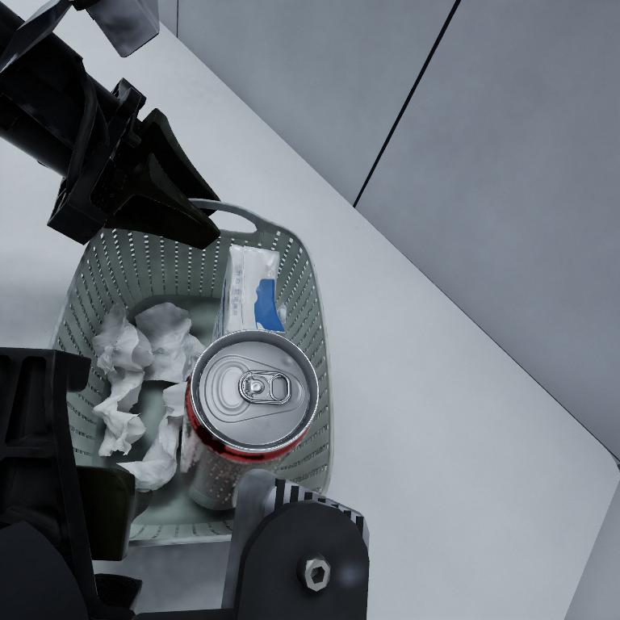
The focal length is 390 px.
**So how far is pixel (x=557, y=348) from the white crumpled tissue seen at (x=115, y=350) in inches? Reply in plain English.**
It comes to 15.4 inches.

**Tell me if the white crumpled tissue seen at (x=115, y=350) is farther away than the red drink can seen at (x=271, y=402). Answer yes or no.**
yes

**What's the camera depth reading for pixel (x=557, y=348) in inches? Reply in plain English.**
About 15.1 inches.

